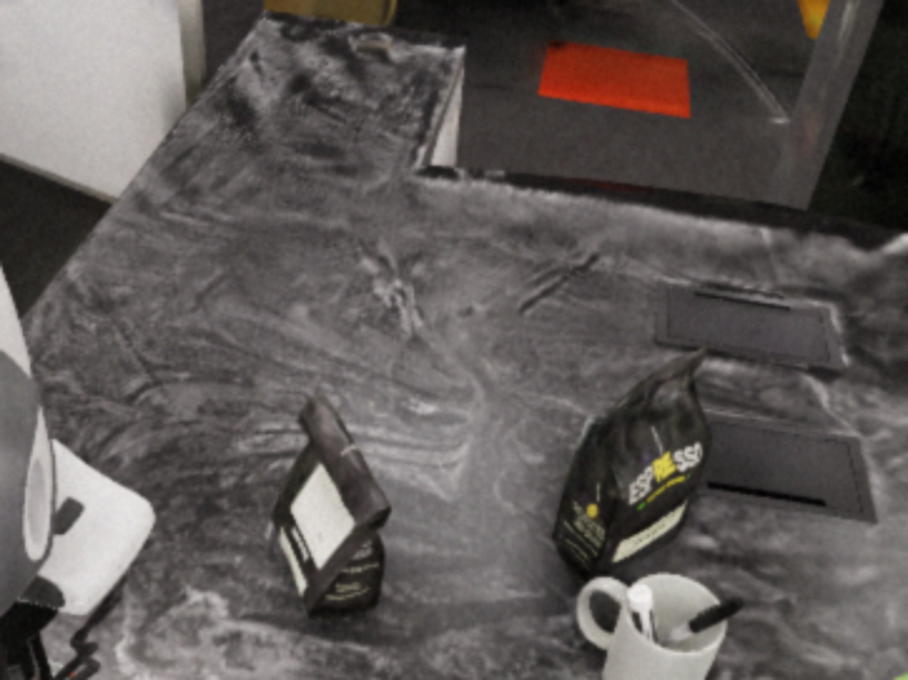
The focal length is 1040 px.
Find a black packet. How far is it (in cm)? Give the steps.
Location: (337, 493)
Endpoints: (304, 446), (368, 609)
Apparent size = sqrt((368 - 304)**2 + (609 - 446)**2) = 175 px
Real size ~ 15.4 cm
Distance from the camera = focal length * real size / apparent size = 1040 * 15.4 / 175 = 91.5 cm
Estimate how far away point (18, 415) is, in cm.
38.7
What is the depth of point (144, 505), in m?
0.50
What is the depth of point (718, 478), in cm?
108.4
